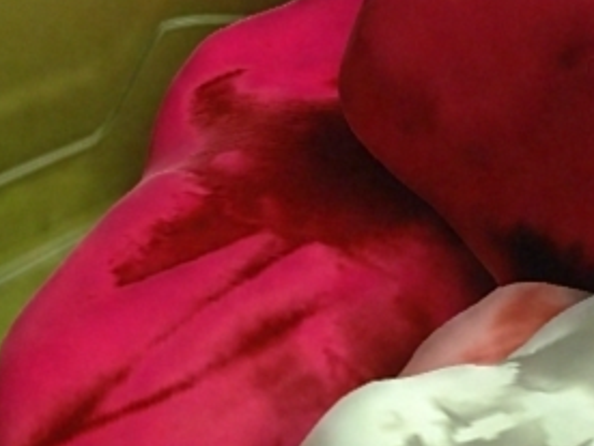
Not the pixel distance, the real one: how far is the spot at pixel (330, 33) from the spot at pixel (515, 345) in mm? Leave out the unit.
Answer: 133
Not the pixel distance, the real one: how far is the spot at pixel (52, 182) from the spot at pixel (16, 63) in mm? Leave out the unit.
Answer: 51
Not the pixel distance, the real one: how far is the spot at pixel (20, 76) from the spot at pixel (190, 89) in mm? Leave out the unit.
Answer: 62
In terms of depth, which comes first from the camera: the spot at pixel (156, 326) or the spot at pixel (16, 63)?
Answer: spot at pixel (156, 326)
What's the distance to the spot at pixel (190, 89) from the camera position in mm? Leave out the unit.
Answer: 187
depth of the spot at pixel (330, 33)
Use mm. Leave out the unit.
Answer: 186
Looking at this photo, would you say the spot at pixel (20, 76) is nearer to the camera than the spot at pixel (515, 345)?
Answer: no
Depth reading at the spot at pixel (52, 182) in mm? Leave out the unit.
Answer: 215
